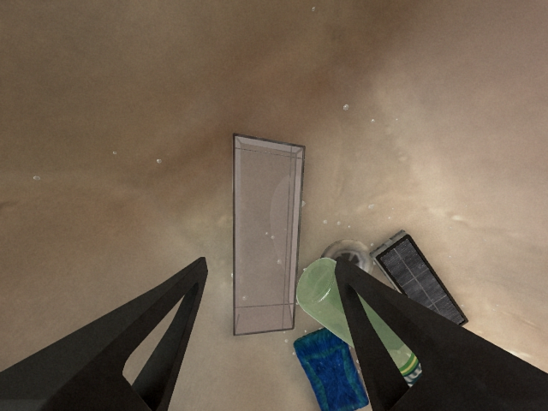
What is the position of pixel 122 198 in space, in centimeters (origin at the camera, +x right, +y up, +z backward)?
(-14.0, 0.7, -15.9)

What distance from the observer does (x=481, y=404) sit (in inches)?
1.46

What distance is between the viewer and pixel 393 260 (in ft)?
0.654

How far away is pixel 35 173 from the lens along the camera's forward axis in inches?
4.50

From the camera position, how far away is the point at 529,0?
0.259ft

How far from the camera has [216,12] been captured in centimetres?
9.6

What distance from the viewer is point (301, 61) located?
16.0 cm

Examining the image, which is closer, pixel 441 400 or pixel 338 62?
pixel 441 400

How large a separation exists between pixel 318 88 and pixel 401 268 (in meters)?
0.220

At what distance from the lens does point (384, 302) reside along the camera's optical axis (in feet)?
0.217

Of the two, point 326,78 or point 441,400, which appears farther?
point 326,78

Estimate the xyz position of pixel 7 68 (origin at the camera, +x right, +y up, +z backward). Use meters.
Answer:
(-0.106, 0.055, -0.068)

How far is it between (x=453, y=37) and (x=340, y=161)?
0.352 ft

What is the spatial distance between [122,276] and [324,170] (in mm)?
205

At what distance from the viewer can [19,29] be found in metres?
0.062

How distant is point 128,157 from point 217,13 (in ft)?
0.419
